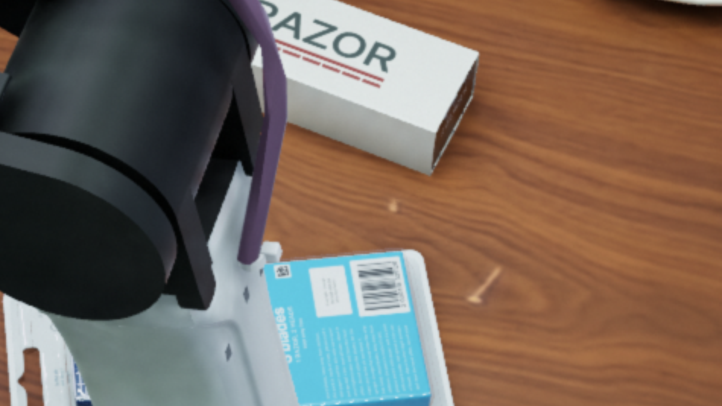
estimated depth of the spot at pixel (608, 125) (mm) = 1160
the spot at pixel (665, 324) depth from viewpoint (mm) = 1090
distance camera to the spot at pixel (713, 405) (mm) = 1065
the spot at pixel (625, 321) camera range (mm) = 1090
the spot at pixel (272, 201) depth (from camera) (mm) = 1121
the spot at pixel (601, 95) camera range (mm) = 1172
